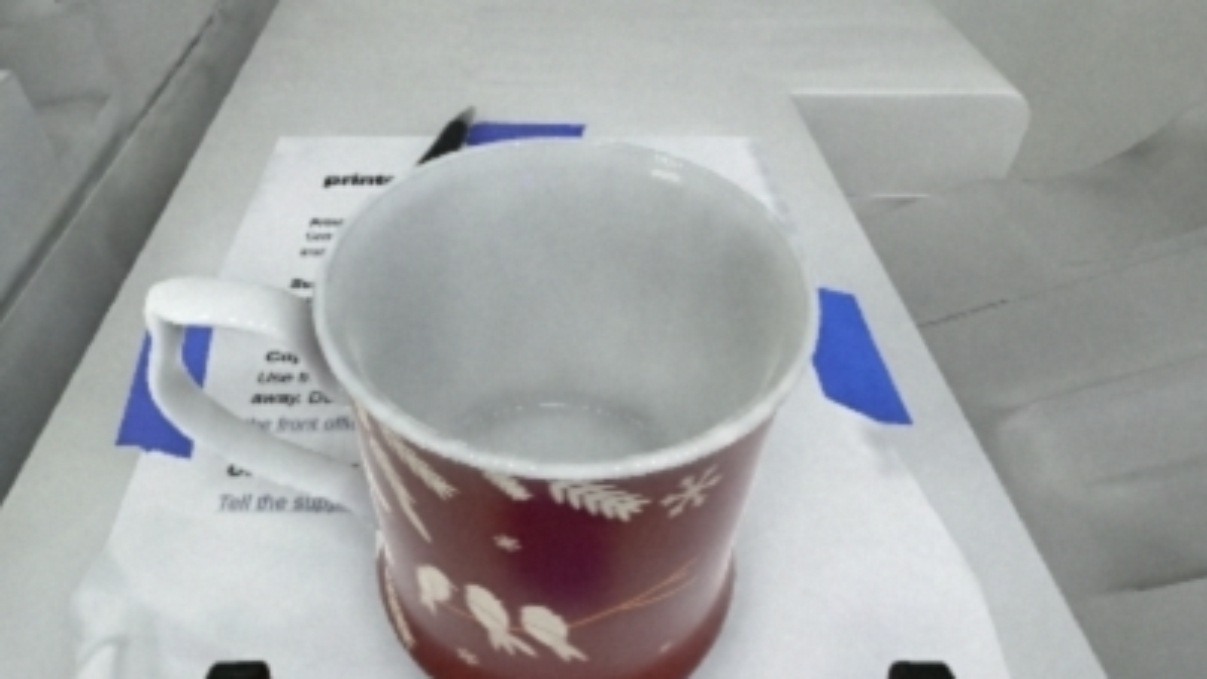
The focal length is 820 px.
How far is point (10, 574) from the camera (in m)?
0.204
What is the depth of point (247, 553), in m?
0.208
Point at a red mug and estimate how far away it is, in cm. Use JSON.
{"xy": [526, 328], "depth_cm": 21.7}
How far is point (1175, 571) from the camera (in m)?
0.277
